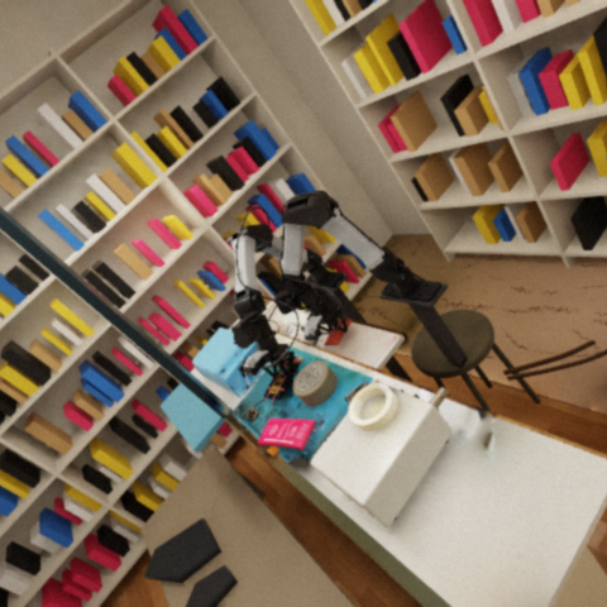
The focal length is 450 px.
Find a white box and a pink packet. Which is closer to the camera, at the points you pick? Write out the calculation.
White box: pixel (397, 453), depth ≈ 82.8 cm
Pink packet: pixel (285, 431), depth ≈ 121.5 cm
Depths: 82.8 < 121.5
Closer to the camera: white box
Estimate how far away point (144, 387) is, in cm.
256.2
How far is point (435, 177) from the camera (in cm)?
239.2
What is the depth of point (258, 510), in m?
1.660
